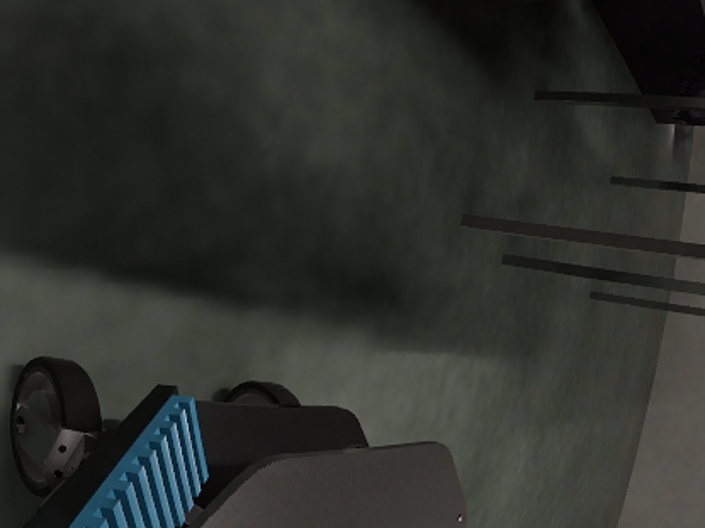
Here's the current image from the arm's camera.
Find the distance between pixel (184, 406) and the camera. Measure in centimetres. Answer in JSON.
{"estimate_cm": 9.7}
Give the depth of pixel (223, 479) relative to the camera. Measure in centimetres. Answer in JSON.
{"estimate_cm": 63.5}
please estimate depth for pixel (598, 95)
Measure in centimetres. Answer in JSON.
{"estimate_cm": 157.6}
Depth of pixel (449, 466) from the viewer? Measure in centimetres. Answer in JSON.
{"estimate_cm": 72.0}
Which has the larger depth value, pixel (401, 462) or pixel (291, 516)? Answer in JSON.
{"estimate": "pixel (401, 462)"}
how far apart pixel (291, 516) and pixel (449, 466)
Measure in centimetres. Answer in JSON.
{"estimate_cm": 27.2}
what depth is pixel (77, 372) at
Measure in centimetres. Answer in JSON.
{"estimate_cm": 63.8}
